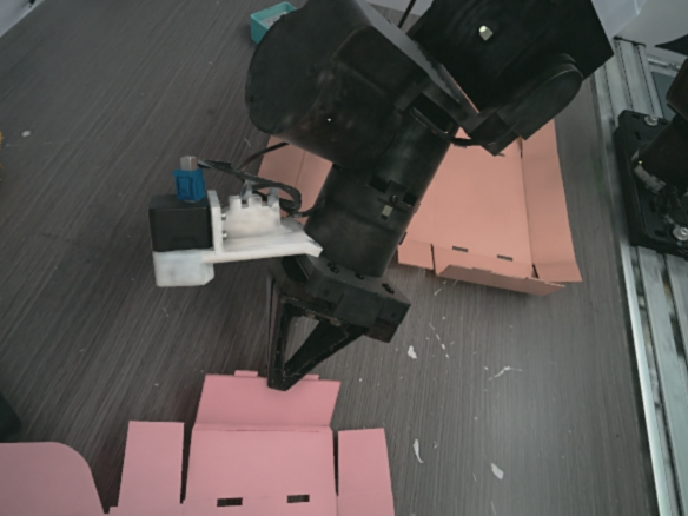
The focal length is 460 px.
Give me the depth of the spot at 176,428. (in millimetres) -> approximately 288 millimeters
which one closer to camera, the spot at 351,454 or the spot at 80,468? -> the spot at 80,468
What is the distance between the spot at 533,146 and the spot at 26,40, measured point to point (millimetres)? -> approximately 587 millimeters
What's the camera depth reading for the spot at 533,146 (millimetres)? -> approximately 518 millimeters
Estimate, in the real 3D scene, the distance from the spot at 252,468 to the spot at 176,428. (in millimetres) -> approximately 56 millimeters
Give the depth of the spot at 252,468 relative to the camera. (in millimetres) -> approximately 299 millimeters
What's the distance from my viewpoint to the spot at 458,454 (millimetres)? -> approximately 339 millimeters
